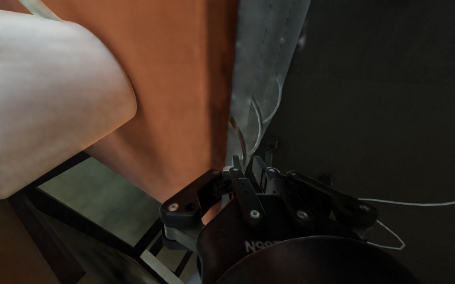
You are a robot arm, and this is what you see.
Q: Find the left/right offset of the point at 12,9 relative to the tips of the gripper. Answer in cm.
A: Approximately 22.5 centimetres left.
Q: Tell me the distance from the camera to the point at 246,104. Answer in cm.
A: Depth: 17.2 centimetres.
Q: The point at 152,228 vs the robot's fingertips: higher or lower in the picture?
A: In the picture, the point at 152,228 appears lower than the robot's fingertips.
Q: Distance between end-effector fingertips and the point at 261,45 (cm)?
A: The point at 261,45 is 13.3 centimetres away.
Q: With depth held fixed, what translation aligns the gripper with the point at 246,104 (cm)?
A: Go 0.2 centimetres right and 7.2 centimetres up.
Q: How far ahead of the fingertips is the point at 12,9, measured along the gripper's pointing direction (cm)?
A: Approx. 0.6 centimetres.
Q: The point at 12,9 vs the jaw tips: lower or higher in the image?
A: In the image, the point at 12,9 appears higher than the jaw tips.
